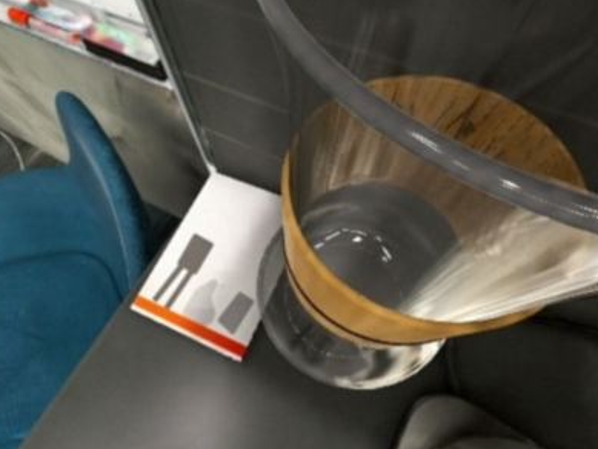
Which lies at a shorter distance from the camera: point (117, 40) or point (255, 266)? Answer in a sentence.
Looking at point (117, 40) and point (255, 266), what sits nearer the lens is point (255, 266).

Say which is more distant from the camera: the board pen at pixel (71, 37) or point (243, 328). Answer in a sentence.
Ranking the board pen at pixel (71, 37) and point (243, 328) by depth, the farther comes out as the board pen at pixel (71, 37).

closer to camera: point (214, 394) or point (57, 25)? Answer in a sentence.
Point (214, 394) and point (57, 25) differ in depth, and the closer of them is point (214, 394).

Is point (80, 29) or point (125, 208) the nearer one? Answer in a sentence.
In the depth comparison of point (80, 29) and point (125, 208), the closer one is point (125, 208).

What's the spatial distance between point (214, 394) and point (117, 40) (m)? Round it. Answer in a sentence.
The segment joining point (214, 394) and point (117, 40) has a length of 0.44 m.

What distance separates the board pen at pixel (71, 37) from point (57, 25) (m)? Round it. Answer in a sentence.
The board pen at pixel (71, 37) and point (57, 25) sit about 0.06 m from each other.

